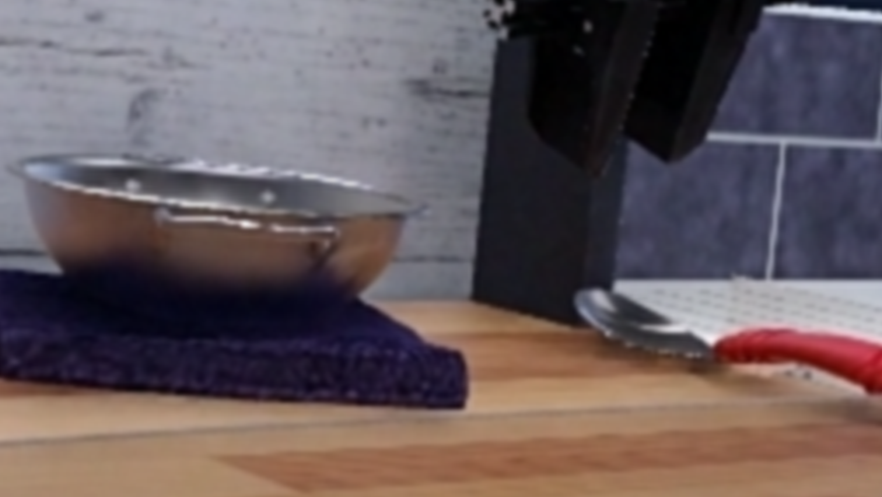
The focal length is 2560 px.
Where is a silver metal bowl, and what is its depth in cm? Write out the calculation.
Pixel: (201, 257)
Edge pixels: (32, 222), (387, 263)
Apparent size = sqrt((387 - 32)**2 + (263 - 222)**2) = 357 px
Real size ~ 8.1 cm
Distance from the camera = focal length * real size / apparent size = 2560 * 8.1 / 357 = 58.1 cm
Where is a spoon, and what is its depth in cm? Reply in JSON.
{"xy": [831, 351], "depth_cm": 63.0}
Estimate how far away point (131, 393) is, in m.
0.553
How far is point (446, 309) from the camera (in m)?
0.735
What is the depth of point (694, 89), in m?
0.645
